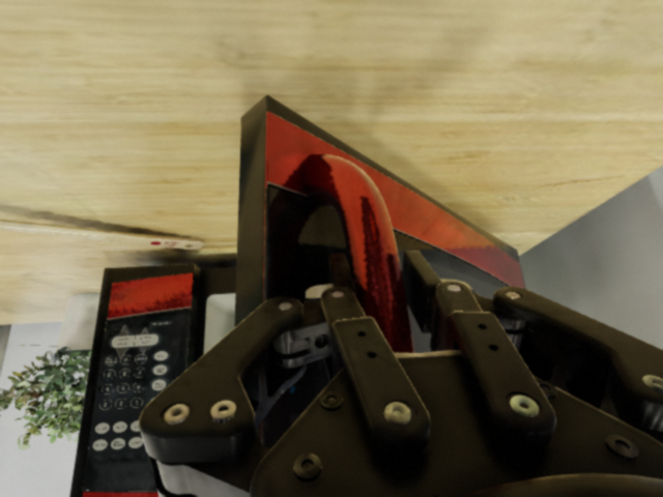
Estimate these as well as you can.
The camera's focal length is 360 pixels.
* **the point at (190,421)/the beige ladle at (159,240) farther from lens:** the beige ladle at (159,240)
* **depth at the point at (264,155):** 168 mm
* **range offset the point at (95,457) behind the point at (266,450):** 275 mm
